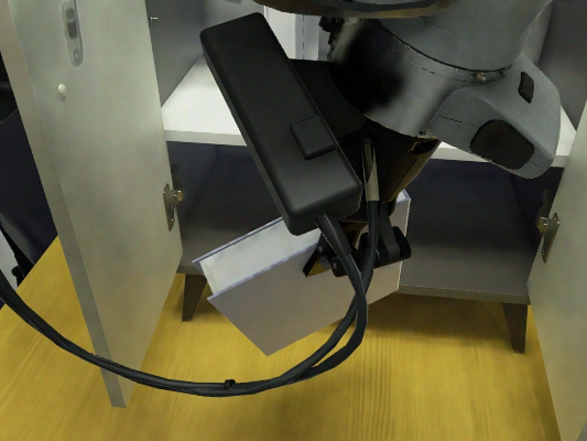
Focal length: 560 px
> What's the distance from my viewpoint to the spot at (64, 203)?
Around 17.4 inches.
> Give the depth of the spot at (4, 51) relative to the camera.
Around 14.6 inches.
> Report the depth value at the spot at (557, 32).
Around 30.7 inches.
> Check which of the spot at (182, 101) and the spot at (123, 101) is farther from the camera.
The spot at (182, 101).
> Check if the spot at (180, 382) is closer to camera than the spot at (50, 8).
Yes.
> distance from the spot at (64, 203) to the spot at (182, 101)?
Around 13.4 inches.
